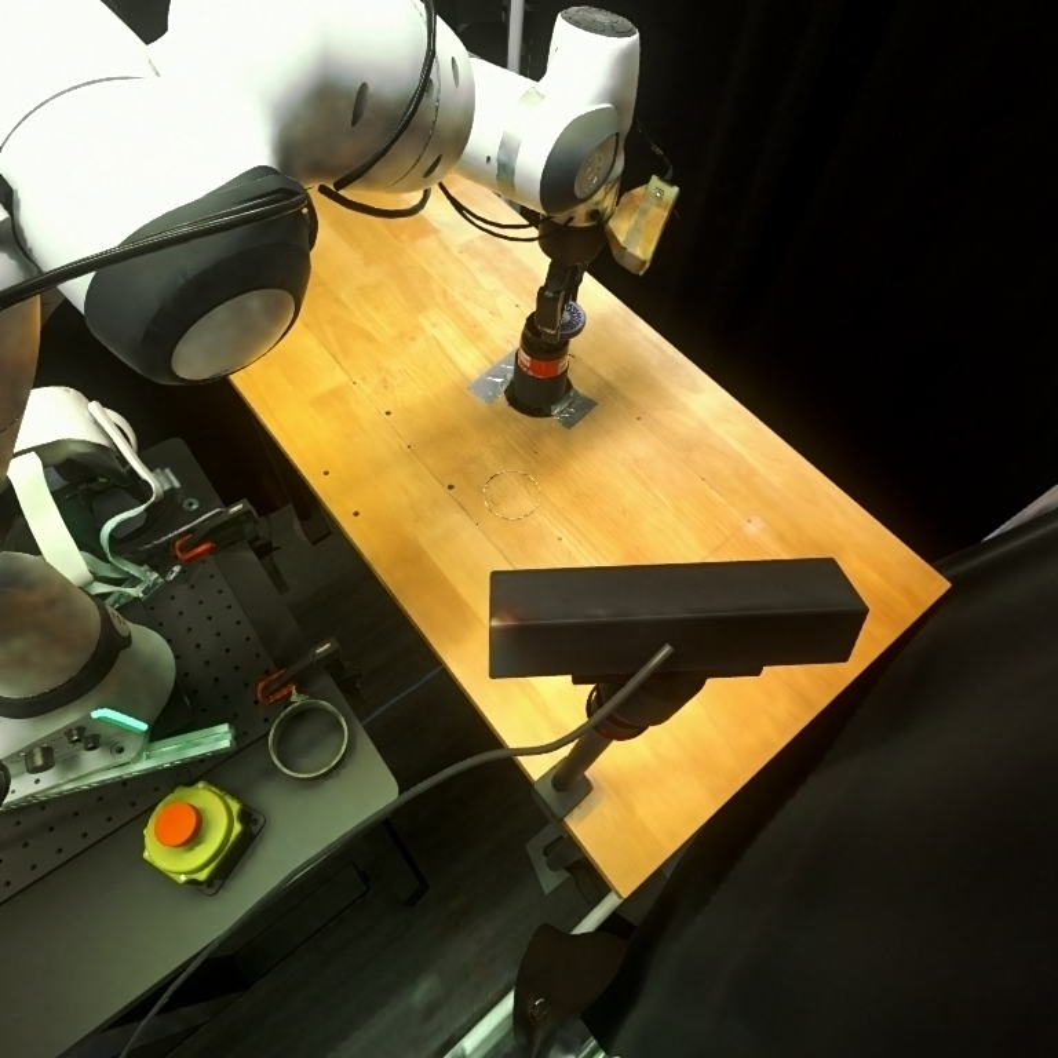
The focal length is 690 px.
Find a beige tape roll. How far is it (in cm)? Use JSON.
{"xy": [342, 752], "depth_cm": 75.8}
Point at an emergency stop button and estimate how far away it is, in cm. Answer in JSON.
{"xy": [212, 847], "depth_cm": 66.8}
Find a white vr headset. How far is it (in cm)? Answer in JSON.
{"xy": [47, 437], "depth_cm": 71.8}
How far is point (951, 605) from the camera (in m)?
0.92
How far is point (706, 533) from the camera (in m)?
0.94
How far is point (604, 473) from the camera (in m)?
0.97
